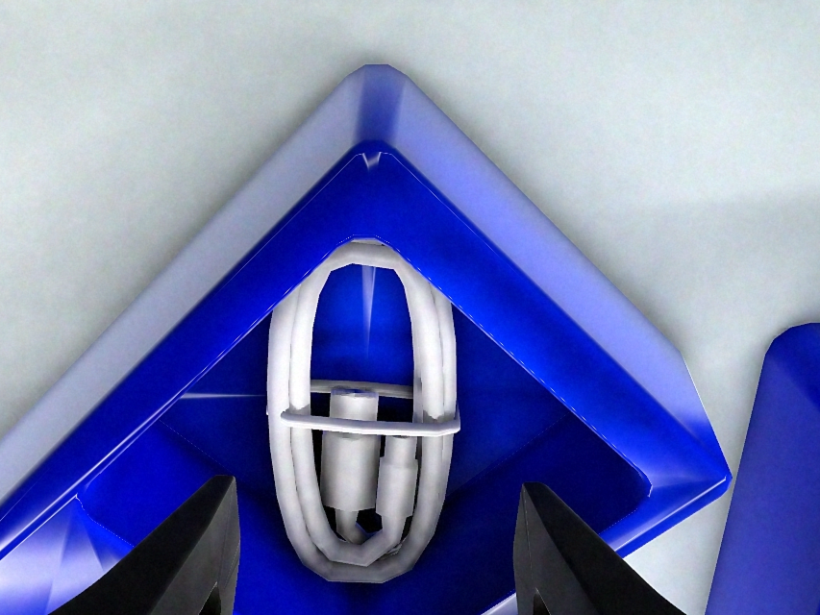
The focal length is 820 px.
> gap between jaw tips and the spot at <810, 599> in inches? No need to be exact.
~3 inches
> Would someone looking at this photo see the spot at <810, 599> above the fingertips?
Nope
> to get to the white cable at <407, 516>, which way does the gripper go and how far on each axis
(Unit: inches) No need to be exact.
0 inches right, then 1 inch down, then 1 inch forward
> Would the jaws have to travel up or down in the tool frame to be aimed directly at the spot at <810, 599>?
Down
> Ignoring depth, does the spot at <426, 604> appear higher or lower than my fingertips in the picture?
Lower
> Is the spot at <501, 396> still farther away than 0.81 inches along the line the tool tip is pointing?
Yep
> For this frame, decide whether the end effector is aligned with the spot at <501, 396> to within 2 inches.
Yep
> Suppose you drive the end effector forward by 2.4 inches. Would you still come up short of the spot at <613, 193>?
Nope
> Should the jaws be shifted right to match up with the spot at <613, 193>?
Yep
